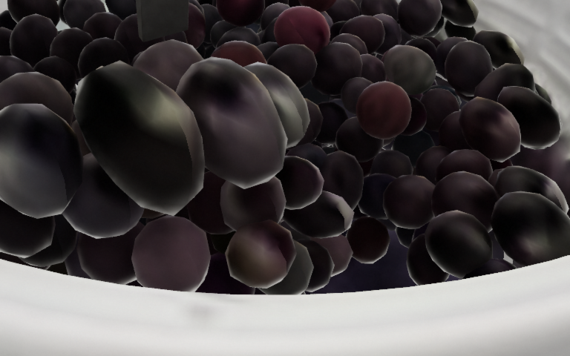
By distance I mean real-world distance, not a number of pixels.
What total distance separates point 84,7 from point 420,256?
0.24m

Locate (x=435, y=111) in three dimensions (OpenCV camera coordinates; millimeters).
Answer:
(79, -35, 333)

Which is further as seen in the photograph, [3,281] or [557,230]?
[557,230]

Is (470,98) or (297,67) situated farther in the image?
(470,98)

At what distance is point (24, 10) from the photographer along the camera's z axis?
1.145 feet

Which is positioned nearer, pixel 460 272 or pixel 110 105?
pixel 110 105

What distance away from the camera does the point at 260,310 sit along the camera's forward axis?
13.5cm

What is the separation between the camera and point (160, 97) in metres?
0.15

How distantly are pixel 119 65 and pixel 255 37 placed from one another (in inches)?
8.38

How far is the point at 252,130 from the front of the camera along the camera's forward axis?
17.1 centimetres

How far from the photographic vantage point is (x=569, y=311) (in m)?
0.14

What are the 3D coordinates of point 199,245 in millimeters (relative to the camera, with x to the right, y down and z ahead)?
(-24, 19, 180)

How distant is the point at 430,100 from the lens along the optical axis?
0.34 meters

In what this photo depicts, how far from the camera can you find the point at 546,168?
360mm

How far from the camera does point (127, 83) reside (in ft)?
0.47

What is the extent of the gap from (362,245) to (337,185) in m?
0.04

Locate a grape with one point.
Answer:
[130,119]

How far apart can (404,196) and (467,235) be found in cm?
5.3
